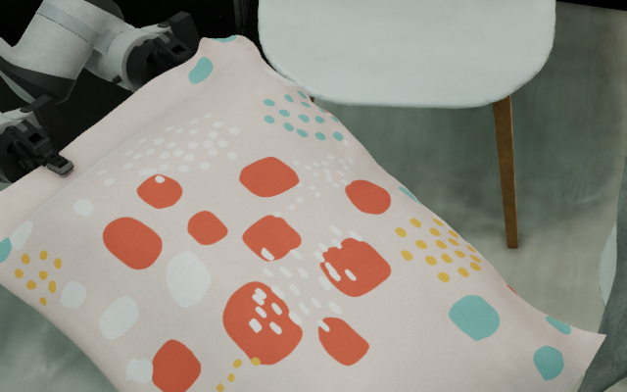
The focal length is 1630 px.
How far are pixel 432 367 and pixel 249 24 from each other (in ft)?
4.553

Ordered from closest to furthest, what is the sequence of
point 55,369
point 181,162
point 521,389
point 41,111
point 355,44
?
point 521,389, point 181,162, point 41,111, point 355,44, point 55,369

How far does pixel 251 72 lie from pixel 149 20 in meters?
0.878

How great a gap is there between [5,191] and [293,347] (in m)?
0.502

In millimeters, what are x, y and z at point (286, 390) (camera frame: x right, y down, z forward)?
(-29, 209, 1749)

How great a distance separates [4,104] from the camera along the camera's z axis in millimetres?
2921

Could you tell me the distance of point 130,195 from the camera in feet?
6.281

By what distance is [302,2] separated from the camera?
249.3 cm

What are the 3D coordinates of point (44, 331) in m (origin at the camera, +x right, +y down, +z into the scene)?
(-0.436, 0.220, 2.644)

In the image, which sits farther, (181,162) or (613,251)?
(613,251)

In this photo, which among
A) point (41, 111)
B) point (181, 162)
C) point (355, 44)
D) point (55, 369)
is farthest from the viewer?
point (55, 369)

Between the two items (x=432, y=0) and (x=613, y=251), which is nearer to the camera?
(x=613, y=251)

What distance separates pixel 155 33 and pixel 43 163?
1.008ft

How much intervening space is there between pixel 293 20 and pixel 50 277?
2.302 feet

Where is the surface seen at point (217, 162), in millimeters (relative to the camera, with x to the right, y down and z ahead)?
(-113, -40, 1931)

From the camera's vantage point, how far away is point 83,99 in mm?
2926

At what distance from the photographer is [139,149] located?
198.8 centimetres

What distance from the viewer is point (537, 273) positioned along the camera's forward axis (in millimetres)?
2698

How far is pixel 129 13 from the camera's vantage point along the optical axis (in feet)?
9.515

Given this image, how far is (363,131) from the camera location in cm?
288.5

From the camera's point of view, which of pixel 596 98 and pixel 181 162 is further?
pixel 596 98

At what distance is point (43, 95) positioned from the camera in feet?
7.262

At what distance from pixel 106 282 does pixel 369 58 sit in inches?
27.71
